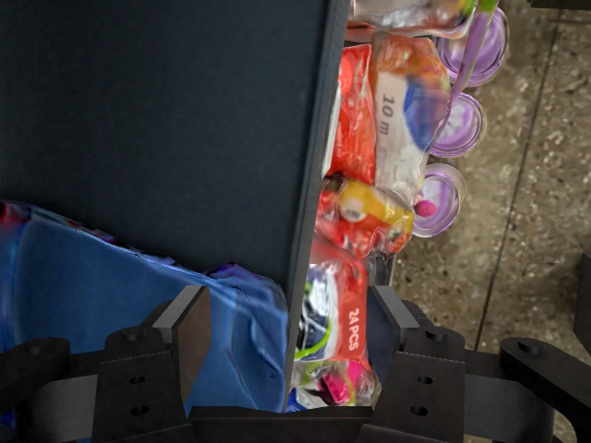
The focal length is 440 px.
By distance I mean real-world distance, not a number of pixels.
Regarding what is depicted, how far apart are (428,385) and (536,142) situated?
77.8 centimetres

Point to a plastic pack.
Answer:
(421, 97)

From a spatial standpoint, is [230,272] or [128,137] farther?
[128,137]

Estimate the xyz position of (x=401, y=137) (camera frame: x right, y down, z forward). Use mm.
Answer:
(141, -113, 582)

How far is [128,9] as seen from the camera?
34.5cm

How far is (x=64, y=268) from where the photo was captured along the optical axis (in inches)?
15.26

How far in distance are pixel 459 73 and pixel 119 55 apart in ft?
1.20

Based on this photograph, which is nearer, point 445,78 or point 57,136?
point 57,136

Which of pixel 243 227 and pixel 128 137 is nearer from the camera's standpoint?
pixel 243 227

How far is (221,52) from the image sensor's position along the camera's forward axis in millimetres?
325

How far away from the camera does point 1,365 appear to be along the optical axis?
0.280 ft

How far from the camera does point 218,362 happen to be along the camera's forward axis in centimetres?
35.0

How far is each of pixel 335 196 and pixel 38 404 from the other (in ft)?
1.92

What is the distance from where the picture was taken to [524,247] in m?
0.76

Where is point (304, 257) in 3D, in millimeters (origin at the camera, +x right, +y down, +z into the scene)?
(7, 28, 349)

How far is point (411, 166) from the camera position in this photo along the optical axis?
0.59 meters

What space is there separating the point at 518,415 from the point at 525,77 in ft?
2.51

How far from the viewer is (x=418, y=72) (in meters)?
0.57
